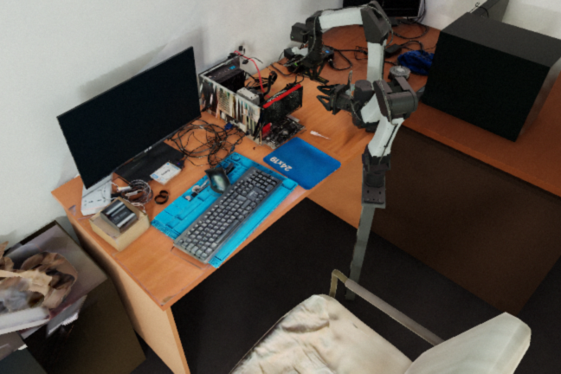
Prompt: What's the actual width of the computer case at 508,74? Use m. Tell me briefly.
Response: I'd estimate 0.45 metres.

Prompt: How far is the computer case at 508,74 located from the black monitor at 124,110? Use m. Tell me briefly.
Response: Just about 1.36 metres.

